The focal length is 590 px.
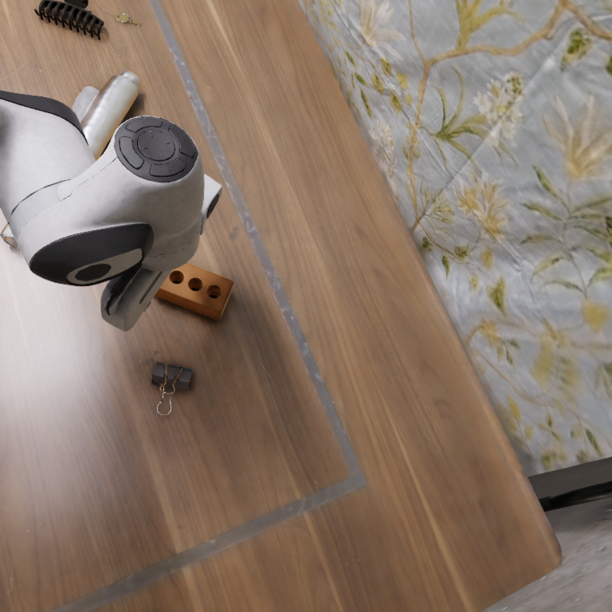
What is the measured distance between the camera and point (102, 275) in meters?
0.550

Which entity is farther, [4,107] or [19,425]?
[19,425]

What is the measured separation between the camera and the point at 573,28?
594mm

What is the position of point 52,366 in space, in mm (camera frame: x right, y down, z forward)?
(-350, 84, 814)

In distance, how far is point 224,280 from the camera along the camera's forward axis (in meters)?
0.869

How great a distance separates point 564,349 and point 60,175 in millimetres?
645

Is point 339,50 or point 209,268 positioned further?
point 339,50

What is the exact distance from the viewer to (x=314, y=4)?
1046 mm

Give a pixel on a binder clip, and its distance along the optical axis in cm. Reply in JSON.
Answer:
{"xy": [165, 377], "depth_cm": 81.4}

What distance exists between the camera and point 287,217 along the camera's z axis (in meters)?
0.974

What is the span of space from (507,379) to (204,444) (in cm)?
46.6

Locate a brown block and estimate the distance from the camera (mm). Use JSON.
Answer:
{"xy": [215, 308], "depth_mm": 851}

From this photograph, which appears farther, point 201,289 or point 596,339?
point 201,289

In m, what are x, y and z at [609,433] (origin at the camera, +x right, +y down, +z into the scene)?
(0.395, 0.167, 0.770)

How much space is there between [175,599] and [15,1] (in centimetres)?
97.9

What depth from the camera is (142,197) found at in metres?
0.502

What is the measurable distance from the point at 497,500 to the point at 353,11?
76.6 centimetres

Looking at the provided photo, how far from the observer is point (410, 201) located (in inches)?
38.51

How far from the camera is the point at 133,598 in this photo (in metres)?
0.741
